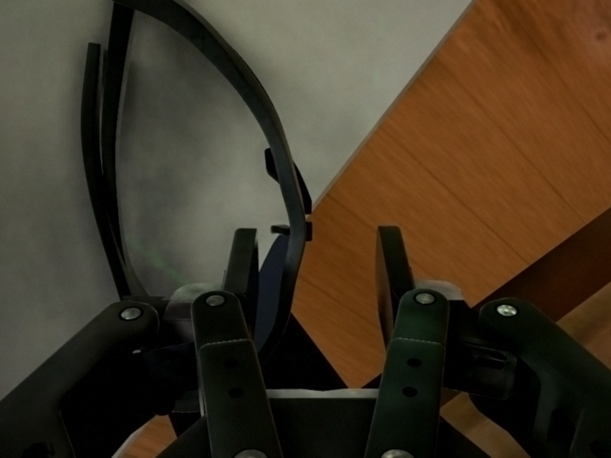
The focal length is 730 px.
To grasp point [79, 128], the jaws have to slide left.
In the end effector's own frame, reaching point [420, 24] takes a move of 4 cm to the right, 6 cm up and 6 cm forward.
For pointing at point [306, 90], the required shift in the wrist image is up.
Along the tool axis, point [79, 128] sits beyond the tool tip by 1 cm.
